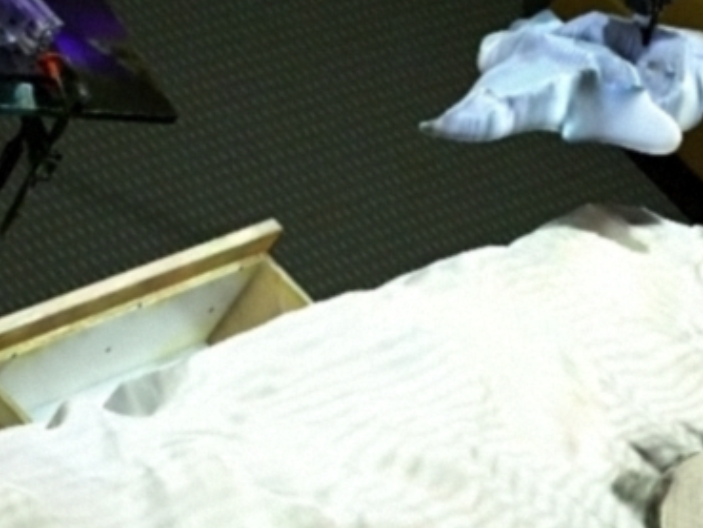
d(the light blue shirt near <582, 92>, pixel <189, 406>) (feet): 2.4
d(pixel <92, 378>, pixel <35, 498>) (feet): 4.3
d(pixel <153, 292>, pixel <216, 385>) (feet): 3.0
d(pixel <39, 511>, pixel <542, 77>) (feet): 3.5
